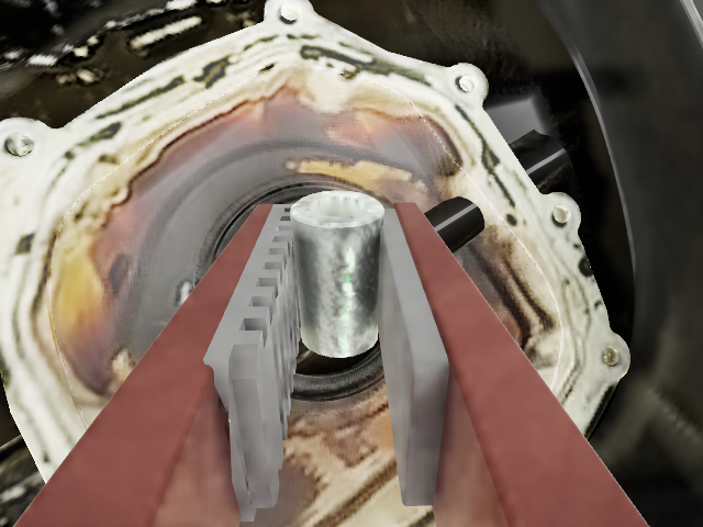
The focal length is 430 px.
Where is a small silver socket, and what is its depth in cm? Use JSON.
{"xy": [336, 236], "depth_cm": 6.0}
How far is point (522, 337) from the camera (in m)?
0.146
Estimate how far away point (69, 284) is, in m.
0.115
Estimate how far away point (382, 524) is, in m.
0.124
